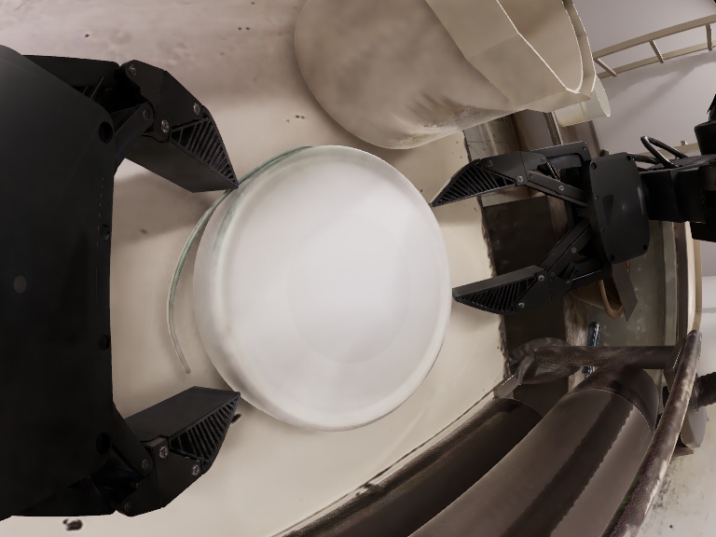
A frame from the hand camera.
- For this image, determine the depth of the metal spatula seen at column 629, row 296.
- 480 mm
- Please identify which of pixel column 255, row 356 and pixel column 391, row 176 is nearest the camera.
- pixel column 255, row 356
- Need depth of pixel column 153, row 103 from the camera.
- 99 mm
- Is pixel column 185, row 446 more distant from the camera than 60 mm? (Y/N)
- Y
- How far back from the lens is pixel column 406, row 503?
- 211 mm
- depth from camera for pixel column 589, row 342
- 513 mm
